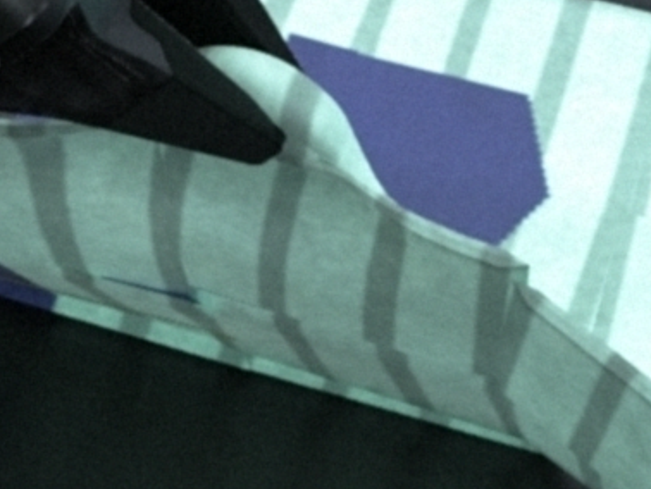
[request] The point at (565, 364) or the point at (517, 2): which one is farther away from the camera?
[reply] The point at (517, 2).
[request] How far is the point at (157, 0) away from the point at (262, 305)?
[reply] 9.9 cm.
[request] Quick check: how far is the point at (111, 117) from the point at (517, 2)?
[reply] 26.7 cm.
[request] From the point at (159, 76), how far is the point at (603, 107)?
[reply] 26.3 cm.
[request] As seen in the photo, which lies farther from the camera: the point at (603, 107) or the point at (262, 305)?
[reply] The point at (603, 107).
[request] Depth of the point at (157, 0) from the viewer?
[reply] 85.6 cm.
